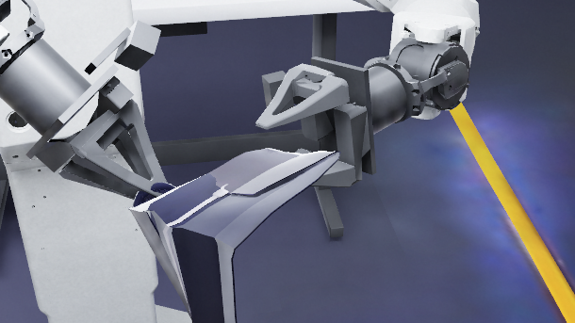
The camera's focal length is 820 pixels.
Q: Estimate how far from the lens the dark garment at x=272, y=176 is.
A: About 63.6 centimeters.
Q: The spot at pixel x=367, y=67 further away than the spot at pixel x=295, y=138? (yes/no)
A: No.
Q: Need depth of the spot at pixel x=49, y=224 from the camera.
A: About 117.5 centimeters.
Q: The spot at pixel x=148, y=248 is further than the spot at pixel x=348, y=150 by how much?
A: About 52.2 centimeters.
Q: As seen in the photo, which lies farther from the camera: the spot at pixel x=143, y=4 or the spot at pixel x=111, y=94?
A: The spot at pixel x=143, y=4.
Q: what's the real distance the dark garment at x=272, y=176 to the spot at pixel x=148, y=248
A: About 66.1 centimeters.
